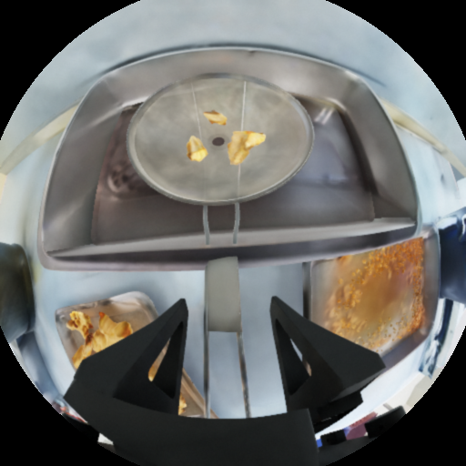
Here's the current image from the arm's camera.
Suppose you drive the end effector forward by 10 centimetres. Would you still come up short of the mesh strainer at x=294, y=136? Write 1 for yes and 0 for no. 1
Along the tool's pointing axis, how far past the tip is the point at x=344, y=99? Approximately 22.7 centimetres.
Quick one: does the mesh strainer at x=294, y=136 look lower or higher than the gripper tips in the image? Higher.
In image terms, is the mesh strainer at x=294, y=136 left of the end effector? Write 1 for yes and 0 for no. 0
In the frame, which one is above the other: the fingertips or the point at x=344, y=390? The fingertips.
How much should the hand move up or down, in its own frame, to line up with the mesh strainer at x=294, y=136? 12.8 centimetres up.
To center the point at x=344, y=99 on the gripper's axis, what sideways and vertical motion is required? 24.2 centimetres right, 25.5 centimetres up.
